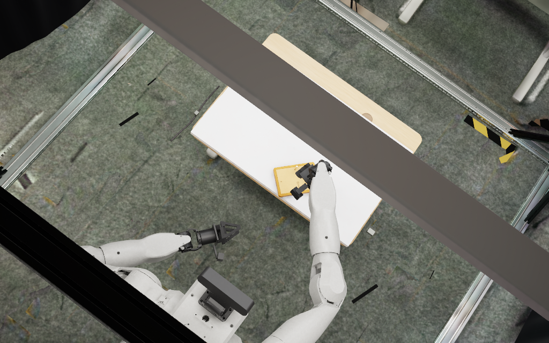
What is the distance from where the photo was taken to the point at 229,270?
350.6cm

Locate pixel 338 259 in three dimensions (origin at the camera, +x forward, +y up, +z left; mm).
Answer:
(2466, -299, -217)

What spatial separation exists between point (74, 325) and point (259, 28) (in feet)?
5.971

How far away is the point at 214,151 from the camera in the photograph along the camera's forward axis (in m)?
2.946

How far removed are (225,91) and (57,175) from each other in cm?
106.3

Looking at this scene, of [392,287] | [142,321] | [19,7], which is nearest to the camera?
[142,321]

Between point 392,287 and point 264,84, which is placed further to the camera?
point 392,287

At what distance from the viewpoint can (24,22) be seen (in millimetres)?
3513

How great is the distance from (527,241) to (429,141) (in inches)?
103.43

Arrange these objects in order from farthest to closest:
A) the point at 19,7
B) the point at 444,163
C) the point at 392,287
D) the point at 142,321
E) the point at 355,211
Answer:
1. the point at 444,163
2. the point at 392,287
3. the point at 19,7
4. the point at 355,211
5. the point at 142,321

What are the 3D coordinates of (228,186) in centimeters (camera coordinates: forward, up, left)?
(363.9, -7.4, 23.1)

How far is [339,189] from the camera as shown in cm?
294.0

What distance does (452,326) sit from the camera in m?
3.551

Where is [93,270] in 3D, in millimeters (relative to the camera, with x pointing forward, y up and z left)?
(1297, -177, 326)

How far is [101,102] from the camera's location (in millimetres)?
3674

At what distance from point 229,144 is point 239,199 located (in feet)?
2.430

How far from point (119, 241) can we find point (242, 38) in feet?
4.758

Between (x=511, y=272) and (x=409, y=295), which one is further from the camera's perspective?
(x=409, y=295)

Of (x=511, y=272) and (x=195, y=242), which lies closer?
(x=511, y=272)

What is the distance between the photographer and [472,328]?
3.605 meters

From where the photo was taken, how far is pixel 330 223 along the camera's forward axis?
8.169 feet

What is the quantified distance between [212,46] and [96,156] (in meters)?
2.380

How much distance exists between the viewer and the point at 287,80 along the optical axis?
1.335 m
